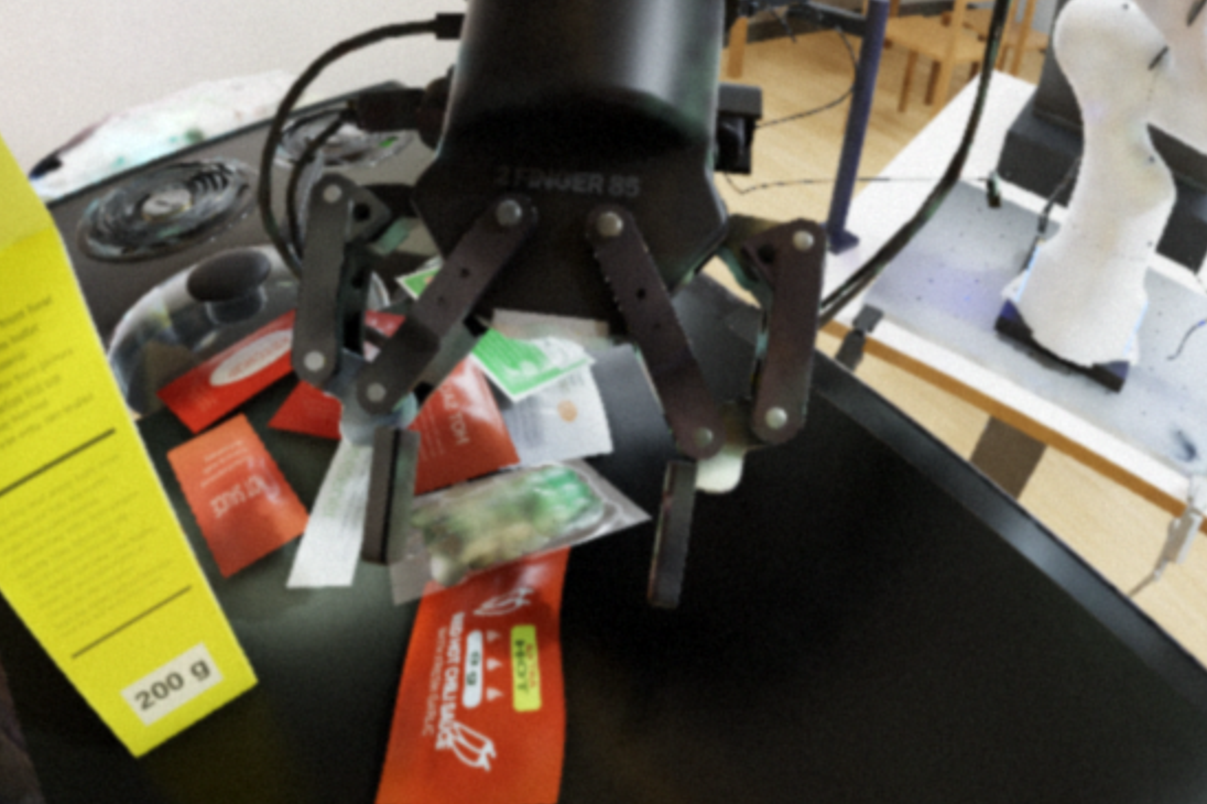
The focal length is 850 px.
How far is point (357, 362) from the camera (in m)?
0.223
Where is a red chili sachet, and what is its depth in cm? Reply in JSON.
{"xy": [509, 750], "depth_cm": 21.8}
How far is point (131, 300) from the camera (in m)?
0.784
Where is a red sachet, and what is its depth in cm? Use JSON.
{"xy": [236, 481], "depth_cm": 28.7}
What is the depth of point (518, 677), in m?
0.233
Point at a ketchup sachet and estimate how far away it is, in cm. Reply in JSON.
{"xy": [236, 382], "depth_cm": 32.6}
